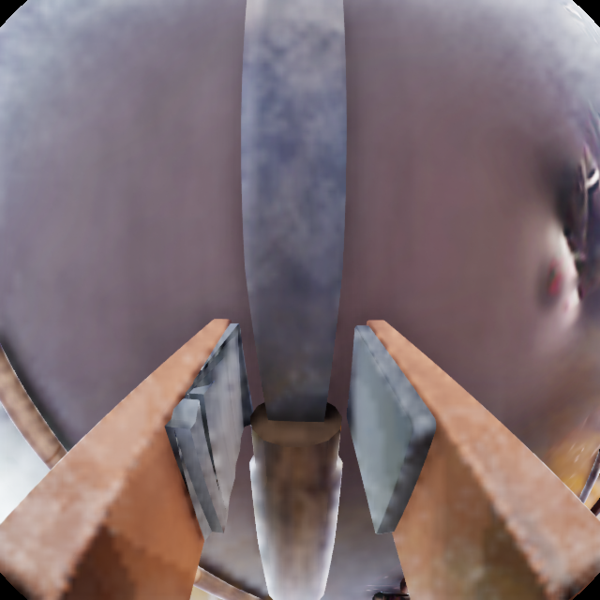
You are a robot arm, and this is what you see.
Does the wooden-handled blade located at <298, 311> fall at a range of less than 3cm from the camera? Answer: No
